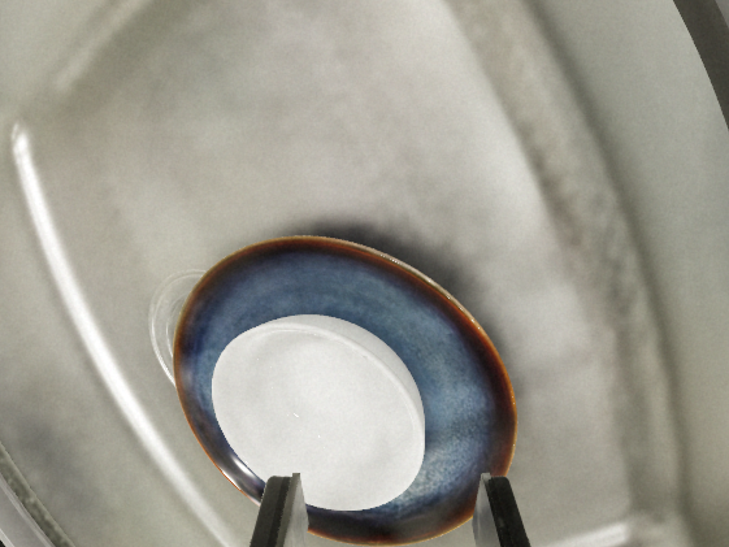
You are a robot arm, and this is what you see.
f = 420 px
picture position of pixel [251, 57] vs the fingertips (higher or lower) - higher
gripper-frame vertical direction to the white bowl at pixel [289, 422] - down
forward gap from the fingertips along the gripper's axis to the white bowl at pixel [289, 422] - 13.2 centimeters
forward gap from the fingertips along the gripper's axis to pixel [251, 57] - 16.0 centimeters
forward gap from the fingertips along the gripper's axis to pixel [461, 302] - 12.9 centimeters
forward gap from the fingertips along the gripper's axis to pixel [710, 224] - 1.2 centimeters
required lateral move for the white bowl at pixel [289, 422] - left
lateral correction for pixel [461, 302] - 4.0 centimeters right
